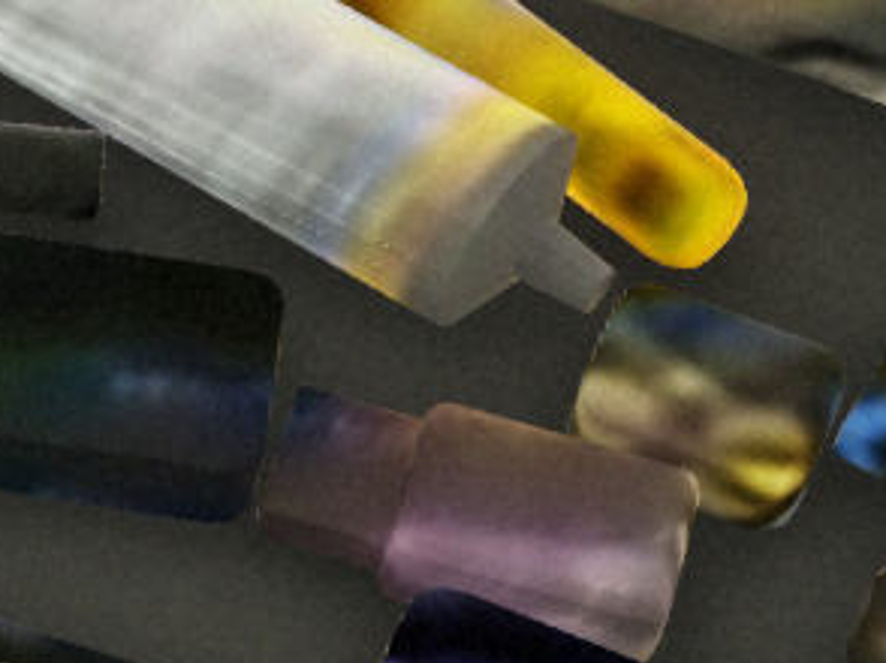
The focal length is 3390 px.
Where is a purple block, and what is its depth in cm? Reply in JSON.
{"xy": [613, 583], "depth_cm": 25.5}
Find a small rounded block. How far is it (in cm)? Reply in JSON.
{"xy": [682, 405], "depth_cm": 26.3}
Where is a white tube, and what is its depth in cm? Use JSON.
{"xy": [311, 128], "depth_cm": 26.9}
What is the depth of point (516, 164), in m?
0.262
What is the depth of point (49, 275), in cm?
26.7
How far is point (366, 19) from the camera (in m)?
0.277
